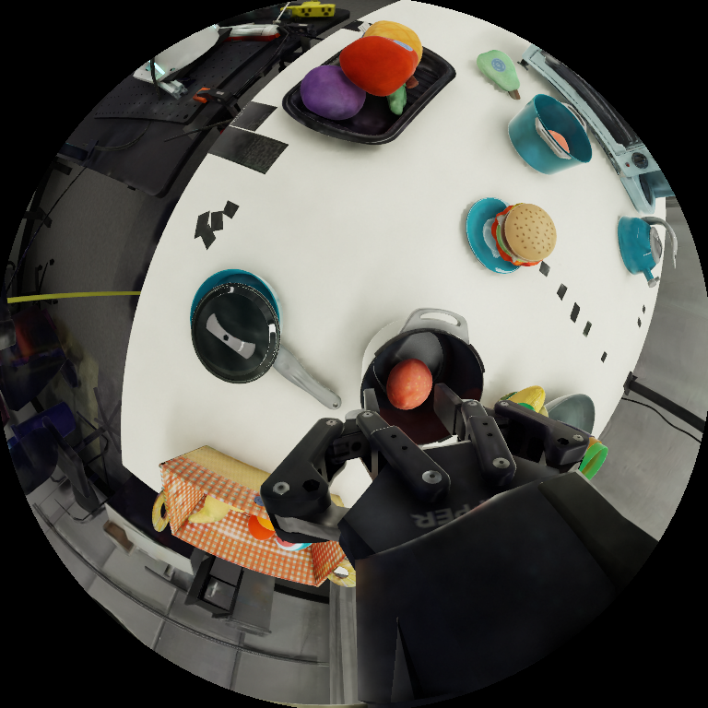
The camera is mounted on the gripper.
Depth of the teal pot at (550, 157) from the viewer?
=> From where the picture was taken, the teal pot at (550, 157) is about 17.2 cm away.
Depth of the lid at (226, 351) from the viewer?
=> From where the picture was taken, the lid at (226, 351) is about 24.3 cm away.
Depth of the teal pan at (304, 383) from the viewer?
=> From where the picture was taken, the teal pan at (304, 383) is about 26.4 cm away.
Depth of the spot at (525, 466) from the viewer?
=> From where the picture was taken, the spot at (525, 466) is about 7.0 cm away.
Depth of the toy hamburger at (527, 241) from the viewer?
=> From where the picture was taken, the toy hamburger at (527, 241) is about 19.4 cm away.
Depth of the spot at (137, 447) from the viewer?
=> From where the picture was taken, the spot at (137, 447) is about 31.9 cm away.
